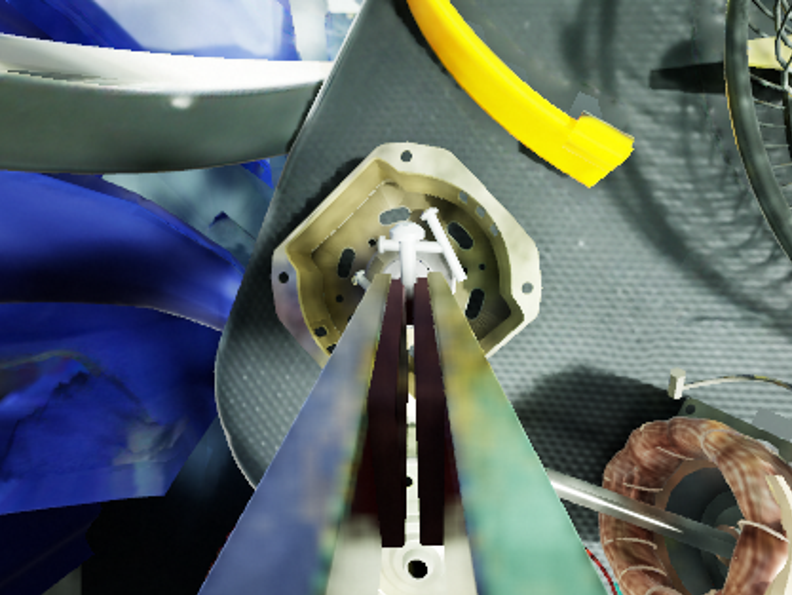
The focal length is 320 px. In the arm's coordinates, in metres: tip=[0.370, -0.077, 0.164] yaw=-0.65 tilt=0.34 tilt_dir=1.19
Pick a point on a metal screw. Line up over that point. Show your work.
Metal screw: at (445, 246)
Going straight down, the gripper lands at: (427, 305)
Gap right in the picture ≈ 0.009 m
Gap up in the picture ≈ 0.027 m
Picture right, in the arm's axes = (cos(yaw), sin(yaw)) = (cos(-0.65), sin(-0.65)) = (0.796, -0.605)
Picture up, in the arm's axes = (-sin(yaw), cos(yaw)) = (0.605, 0.796)
Move = gap right × picture right + gap up × picture up = 0.009 × (0.796, -0.605) + 0.027 × (0.605, 0.796) = (0.023, 0.016) m
New position = tip + move = (0.370, -0.077) + (0.023, 0.016) = (0.393, -0.061) m
Length of the move = √(0.023² + 0.016²) = 0.028 m
Lined up before the move (within 0.02 m)? 0.028 ≥ 0.02, so no
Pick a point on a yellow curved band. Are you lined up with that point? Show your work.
Yellow curved band: at (466, 63)
Going straight down, the gripper lands at: (427, 305)
Gap right in the picture ≈ 0.019 m
Gap up in the picture ≈ 0.102 m
Picture right, in the arm's axes = (cos(yaw), sin(yaw)) = (cos(-0.65), sin(-0.65)) = (0.796, -0.605)
Picture up, in the arm's axes = (-sin(yaw), cos(yaw)) = (0.605, 0.796)
Move = gap right × picture right + gap up × picture up = 0.019 × (0.796, -0.605) + 0.102 × (0.605, 0.796) = (0.077, 0.070) m
New position = tip + move = (0.370, -0.077) + (0.077, 0.070) = (0.447, -0.007) m
Length of the move = √(0.077² + 0.070²) = 0.104 m
Lined up (within 0.02 m)? 0.104 ≥ 0.02, so no
